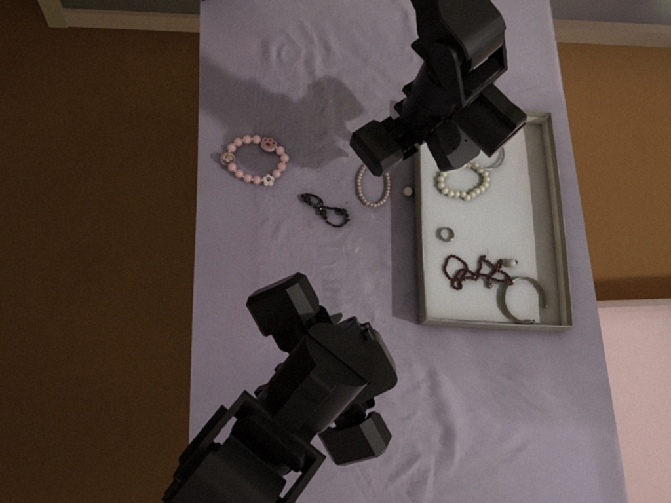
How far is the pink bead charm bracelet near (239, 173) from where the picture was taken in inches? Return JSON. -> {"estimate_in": 34.2}
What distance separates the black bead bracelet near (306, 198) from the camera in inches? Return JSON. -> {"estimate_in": 34.6}
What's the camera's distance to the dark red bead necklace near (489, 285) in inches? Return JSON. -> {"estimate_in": 34.9}
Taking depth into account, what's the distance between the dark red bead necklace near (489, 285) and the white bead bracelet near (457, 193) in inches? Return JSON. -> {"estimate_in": 5.7}
